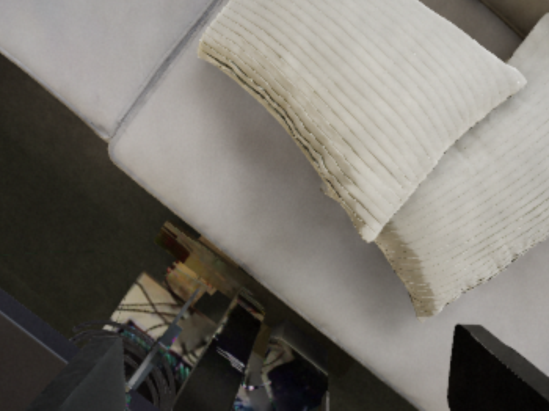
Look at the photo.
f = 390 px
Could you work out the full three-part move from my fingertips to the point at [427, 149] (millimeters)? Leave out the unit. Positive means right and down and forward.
[178, -54, 357]
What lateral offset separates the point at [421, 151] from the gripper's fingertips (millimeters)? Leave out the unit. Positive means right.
170
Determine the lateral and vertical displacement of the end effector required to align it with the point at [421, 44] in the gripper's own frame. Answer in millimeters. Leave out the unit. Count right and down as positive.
[170, -178]
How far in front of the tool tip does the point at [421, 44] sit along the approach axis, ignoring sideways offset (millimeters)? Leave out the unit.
367
